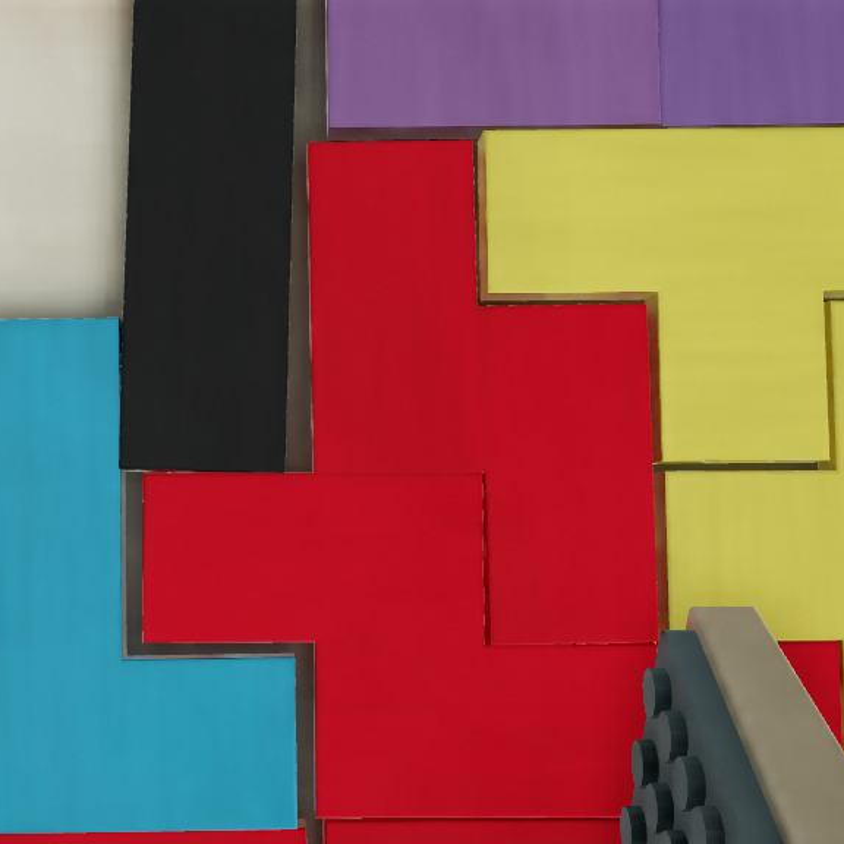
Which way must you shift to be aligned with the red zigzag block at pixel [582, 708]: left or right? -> Right
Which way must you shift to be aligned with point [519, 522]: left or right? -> Right
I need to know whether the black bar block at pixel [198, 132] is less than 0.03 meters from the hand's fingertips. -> No
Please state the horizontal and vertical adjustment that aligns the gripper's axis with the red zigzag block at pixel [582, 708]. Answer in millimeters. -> Right 26 millimeters; down 16 millimeters
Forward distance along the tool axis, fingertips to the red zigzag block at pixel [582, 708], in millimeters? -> Around 19 millimeters
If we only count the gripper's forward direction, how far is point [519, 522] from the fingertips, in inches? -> Around 1.1 inches
